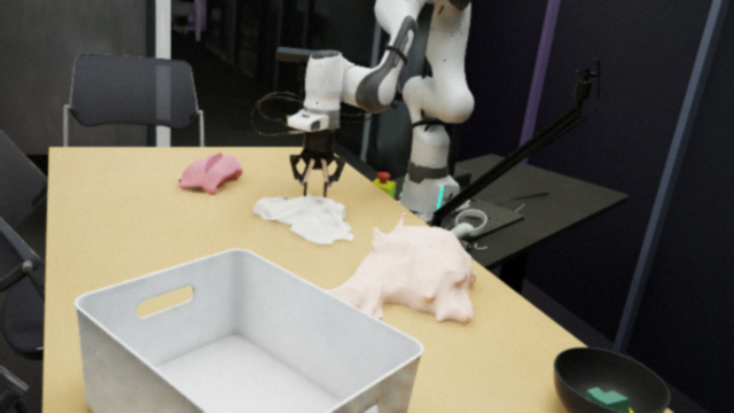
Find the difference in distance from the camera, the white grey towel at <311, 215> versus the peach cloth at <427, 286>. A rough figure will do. Just about 0.4 m.
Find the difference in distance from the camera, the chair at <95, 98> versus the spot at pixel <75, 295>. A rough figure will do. Just about 1.4 m.
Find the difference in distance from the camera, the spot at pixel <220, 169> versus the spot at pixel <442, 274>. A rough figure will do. Just about 0.5 m.
